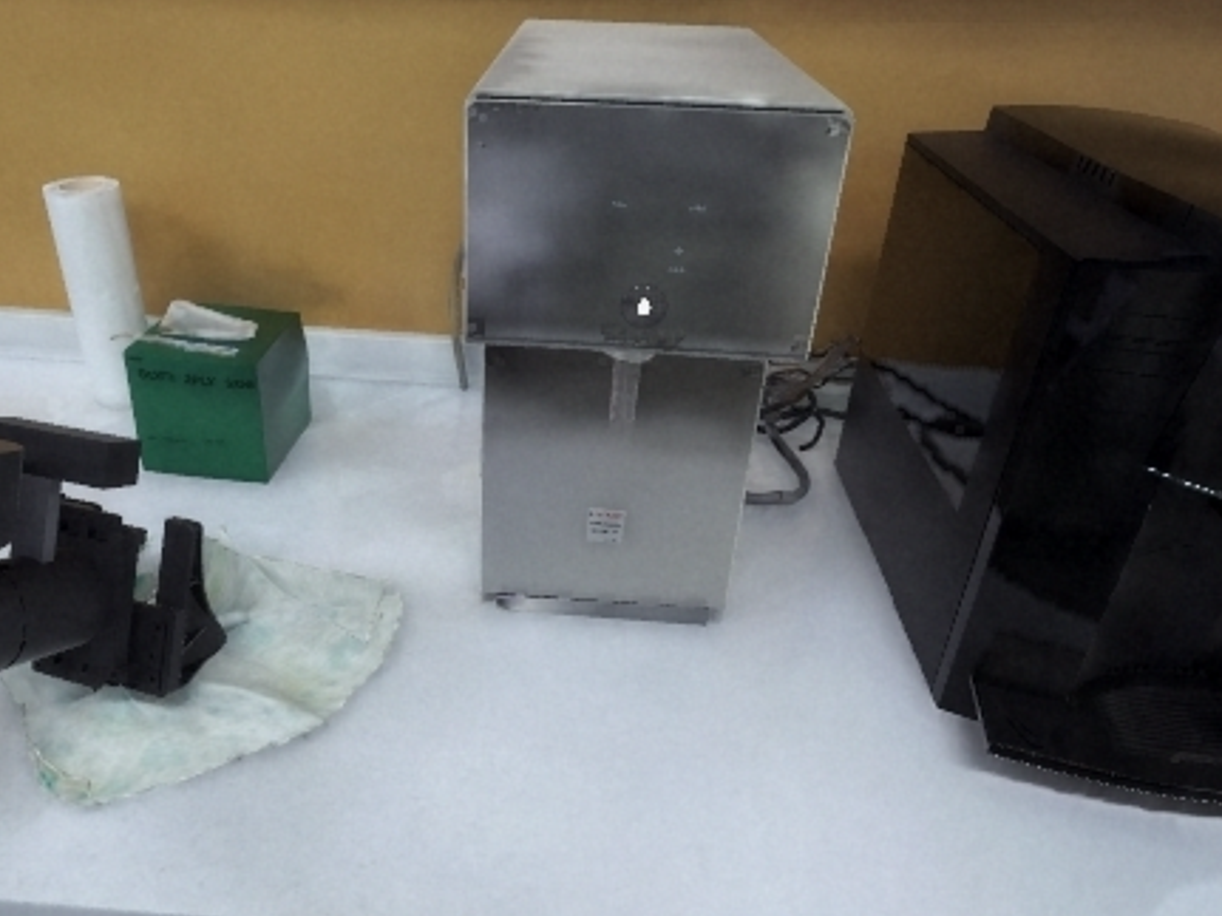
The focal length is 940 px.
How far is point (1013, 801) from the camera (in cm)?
56.1
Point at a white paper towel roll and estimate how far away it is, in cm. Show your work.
Position in the image: (114, 307)
Opposite edges: (68, 300), (138, 283)
Apparent size = sqrt((138 - 68)**2 + (300 - 283)**2) = 72 px
True size ~ 6.4 cm
Depth = focal length * true size / apparent size = 940 * 6.4 / 72 = 83.6 cm
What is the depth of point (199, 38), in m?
0.875
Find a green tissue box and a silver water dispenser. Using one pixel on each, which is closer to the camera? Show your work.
Green tissue box: pixel (245, 384), depth ~ 77.4 cm
Silver water dispenser: pixel (622, 267), depth ~ 46.3 cm
Comparison: 46.3 < 77.4
Answer: silver water dispenser
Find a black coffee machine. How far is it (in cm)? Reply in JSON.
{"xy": [1183, 415], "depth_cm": 48.0}
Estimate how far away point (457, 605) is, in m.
0.693
